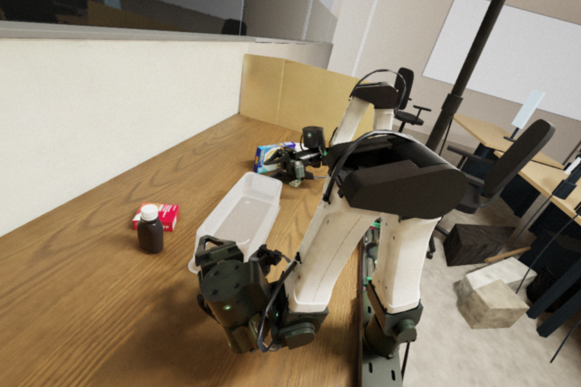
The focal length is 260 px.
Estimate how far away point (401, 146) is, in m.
0.296
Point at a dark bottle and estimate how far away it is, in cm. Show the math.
Location: (151, 229)
Endpoints: (137, 236), (163, 233)
Size in the image = √((163 − 137)² + (236 − 233)²) = 26 px
Actual size ≈ 5.4 cm
Distance from the camera = focal length × actual size ÷ size in the image = 260 × 5.4 ÷ 26 = 54.0 cm
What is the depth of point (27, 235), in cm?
53.8
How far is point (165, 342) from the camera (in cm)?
43.4
